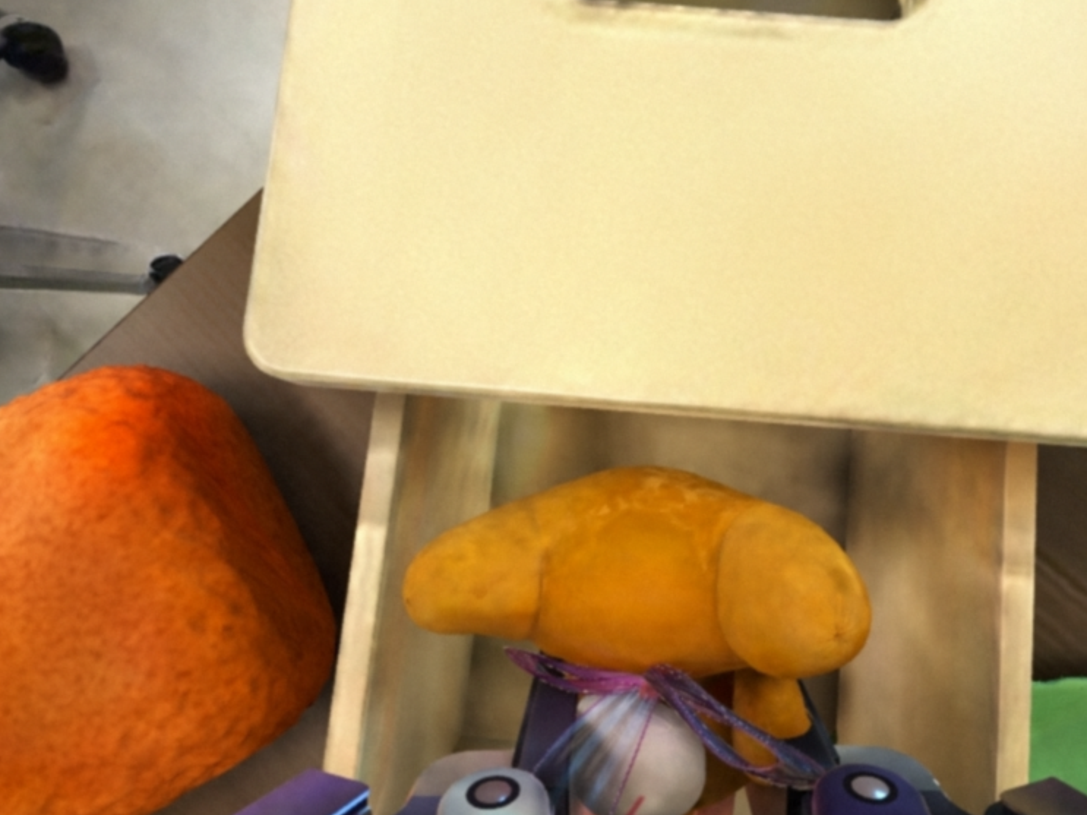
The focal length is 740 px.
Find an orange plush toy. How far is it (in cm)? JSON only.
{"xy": [654, 667], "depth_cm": 9.7}
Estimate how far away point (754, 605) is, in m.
0.09
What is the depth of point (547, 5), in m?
0.12
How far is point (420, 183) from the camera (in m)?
0.12
